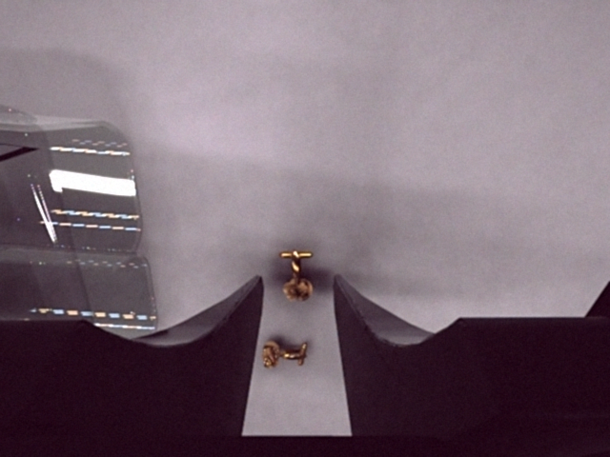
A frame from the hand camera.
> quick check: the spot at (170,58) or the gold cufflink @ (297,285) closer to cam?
the spot at (170,58)
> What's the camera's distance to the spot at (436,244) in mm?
150 mm
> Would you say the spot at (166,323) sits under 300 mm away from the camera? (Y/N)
Y
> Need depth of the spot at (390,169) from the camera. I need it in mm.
136 mm
